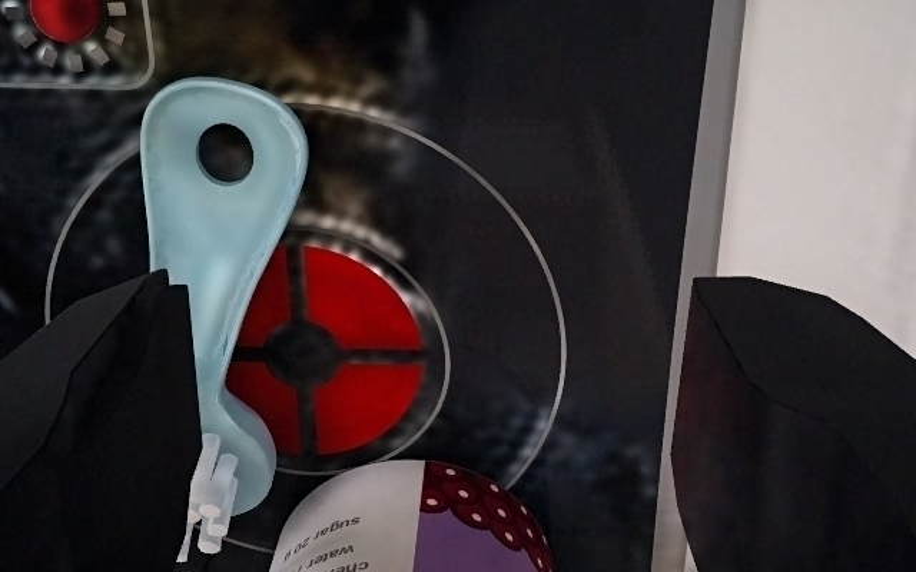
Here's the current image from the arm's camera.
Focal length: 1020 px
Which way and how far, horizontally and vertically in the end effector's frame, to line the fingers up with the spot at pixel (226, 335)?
You'd move 4.3 centimetres left and 3.6 centimetres down.
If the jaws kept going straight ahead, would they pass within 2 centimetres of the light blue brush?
Nope
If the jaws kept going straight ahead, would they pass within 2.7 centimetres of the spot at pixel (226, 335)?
Nope
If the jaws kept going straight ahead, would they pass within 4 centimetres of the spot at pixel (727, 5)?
Nope
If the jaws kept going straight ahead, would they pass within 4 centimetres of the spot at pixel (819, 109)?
Nope
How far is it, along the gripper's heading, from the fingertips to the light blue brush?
9.2 centimetres more.
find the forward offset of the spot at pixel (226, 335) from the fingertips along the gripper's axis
Still 8.6 centimetres.
